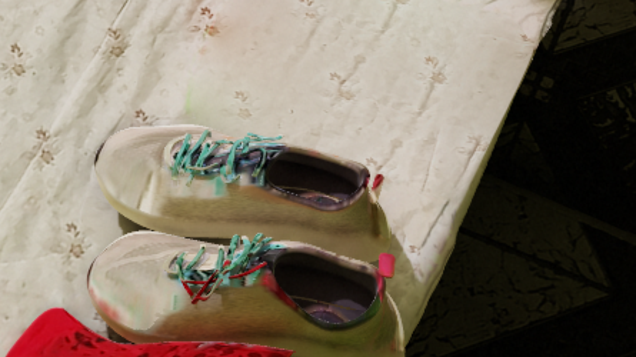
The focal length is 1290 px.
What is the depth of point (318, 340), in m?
1.215
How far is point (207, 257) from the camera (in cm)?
123.4
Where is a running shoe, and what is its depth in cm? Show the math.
Position in the image: (172, 289)
Edge pixels: (87, 273), (399, 315)
Size in the image = sqrt((399 - 87)^2 + (315 - 273)^2) = 315 px
True size: about 30.1 cm
Depth = focal length * true size / size in the image = 1290 * 30.1 / 315 = 123.3 cm
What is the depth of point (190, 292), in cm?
120.6
